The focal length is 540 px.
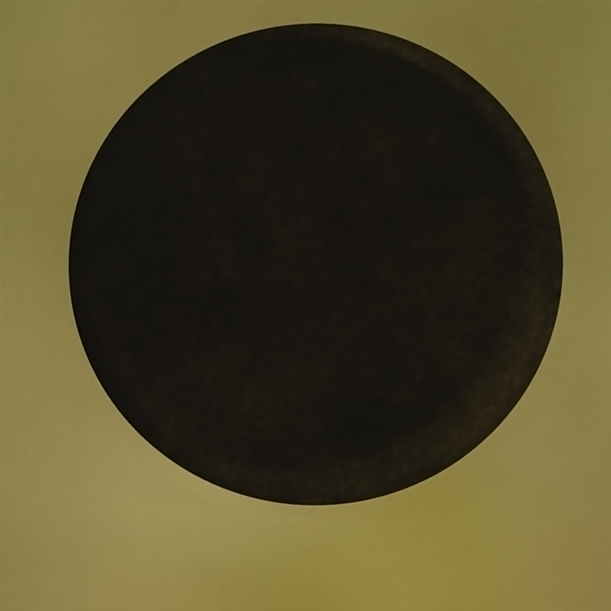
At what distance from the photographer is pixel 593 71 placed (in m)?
0.198

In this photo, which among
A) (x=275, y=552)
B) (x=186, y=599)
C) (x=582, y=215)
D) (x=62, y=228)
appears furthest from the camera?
(x=62, y=228)

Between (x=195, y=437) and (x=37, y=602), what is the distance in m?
0.185

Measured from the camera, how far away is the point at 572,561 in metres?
0.099

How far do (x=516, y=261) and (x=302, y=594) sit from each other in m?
0.215

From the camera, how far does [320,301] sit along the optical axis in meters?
0.278

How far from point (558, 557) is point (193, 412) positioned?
199 mm

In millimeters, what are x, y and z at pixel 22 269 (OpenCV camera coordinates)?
(-113, -14, 214)

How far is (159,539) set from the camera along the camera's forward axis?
0.462ft

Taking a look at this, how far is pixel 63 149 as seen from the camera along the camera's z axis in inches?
9.51

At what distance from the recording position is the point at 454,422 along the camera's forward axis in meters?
0.270

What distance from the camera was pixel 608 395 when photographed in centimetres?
16.3

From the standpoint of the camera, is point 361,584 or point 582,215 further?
point 582,215

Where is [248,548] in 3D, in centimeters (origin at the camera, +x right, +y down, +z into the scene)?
(-1.7, 7.0, 15.5)

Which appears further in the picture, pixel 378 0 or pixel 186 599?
pixel 378 0

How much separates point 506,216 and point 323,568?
0.211 meters

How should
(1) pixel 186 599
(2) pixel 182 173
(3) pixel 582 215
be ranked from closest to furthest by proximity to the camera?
(1) pixel 186 599 → (3) pixel 582 215 → (2) pixel 182 173

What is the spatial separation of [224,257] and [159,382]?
0.073m

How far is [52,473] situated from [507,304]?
223 mm

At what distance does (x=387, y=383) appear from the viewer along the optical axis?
273 millimetres

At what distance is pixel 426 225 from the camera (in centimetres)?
28.3

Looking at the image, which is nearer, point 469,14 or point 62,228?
point 469,14

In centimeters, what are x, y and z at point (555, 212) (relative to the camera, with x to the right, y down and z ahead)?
(13.2, -4.9, 28.3)
